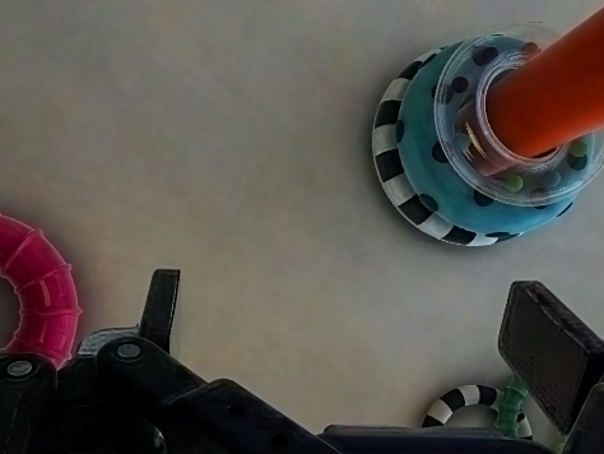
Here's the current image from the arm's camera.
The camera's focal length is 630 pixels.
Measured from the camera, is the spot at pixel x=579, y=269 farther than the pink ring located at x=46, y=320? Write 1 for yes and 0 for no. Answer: 1
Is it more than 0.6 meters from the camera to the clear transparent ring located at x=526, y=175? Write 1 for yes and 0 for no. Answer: 0
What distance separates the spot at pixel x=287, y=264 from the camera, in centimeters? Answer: roughly 32.3 centimeters
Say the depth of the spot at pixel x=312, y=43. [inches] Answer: roughly 13.6 inches
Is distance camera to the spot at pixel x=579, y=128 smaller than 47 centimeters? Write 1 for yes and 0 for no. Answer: 1
